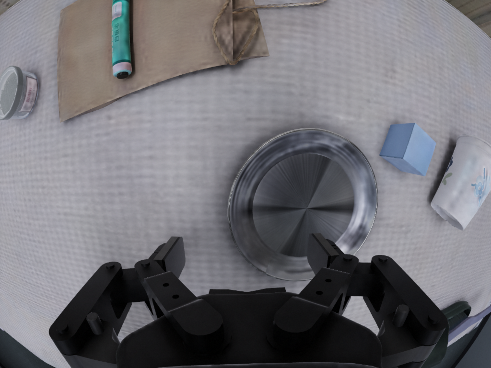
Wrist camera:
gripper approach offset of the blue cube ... 0.008 meters
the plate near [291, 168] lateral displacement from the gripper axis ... Right 0.038 meters
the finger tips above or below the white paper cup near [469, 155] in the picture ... Below
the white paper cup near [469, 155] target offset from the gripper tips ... Right 0.234 meters / up 0.073 meters / forward 0.005 meters
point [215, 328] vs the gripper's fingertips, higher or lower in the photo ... Lower
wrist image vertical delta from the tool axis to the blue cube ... Up 0.071 meters
